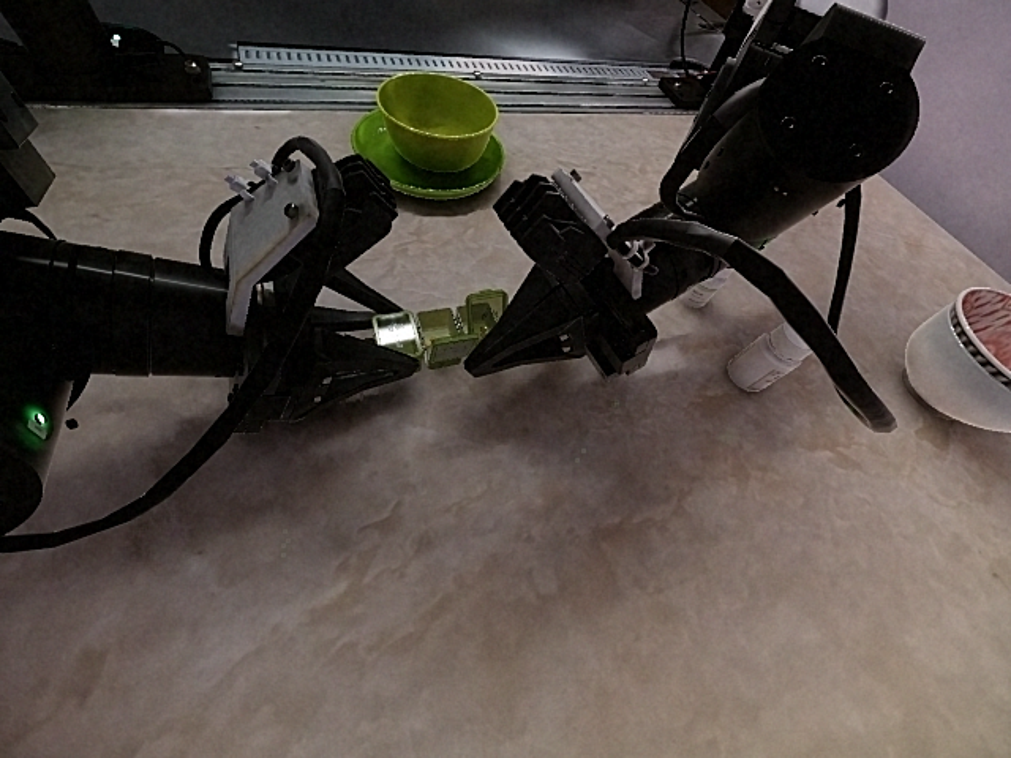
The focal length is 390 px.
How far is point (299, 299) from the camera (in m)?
0.11
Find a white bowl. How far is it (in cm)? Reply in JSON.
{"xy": [932, 379], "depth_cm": 32.1}
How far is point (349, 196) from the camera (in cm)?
15.9
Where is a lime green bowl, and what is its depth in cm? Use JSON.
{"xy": [414, 122], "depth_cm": 40.7}
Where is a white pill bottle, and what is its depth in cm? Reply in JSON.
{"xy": [759, 365], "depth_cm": 30.1}
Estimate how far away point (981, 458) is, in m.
0.33
